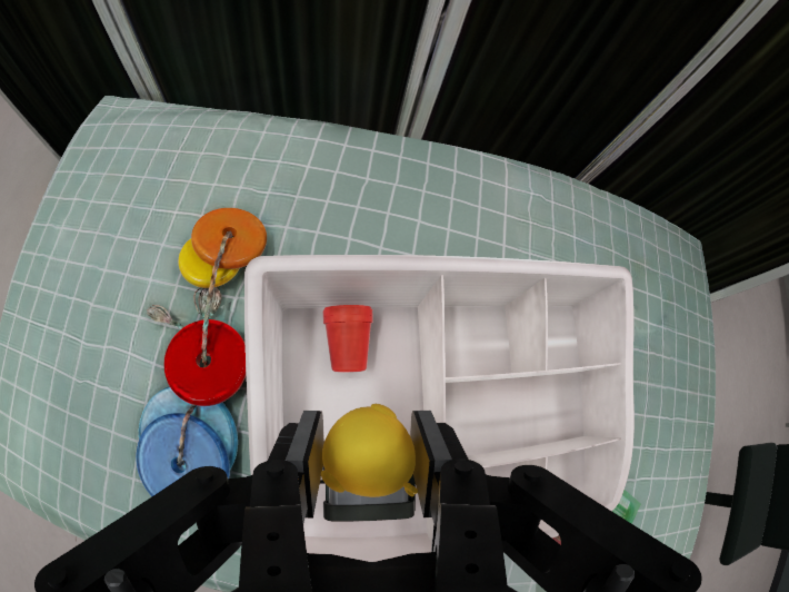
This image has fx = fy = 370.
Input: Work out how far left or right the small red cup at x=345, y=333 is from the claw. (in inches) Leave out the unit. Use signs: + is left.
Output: +0.4
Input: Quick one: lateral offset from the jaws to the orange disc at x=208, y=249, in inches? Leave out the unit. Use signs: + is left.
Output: +6.5
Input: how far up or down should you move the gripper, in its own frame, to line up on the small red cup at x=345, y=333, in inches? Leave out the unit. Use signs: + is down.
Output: -1.0
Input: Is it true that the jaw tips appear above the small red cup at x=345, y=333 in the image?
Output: no
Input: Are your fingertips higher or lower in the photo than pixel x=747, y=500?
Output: higher
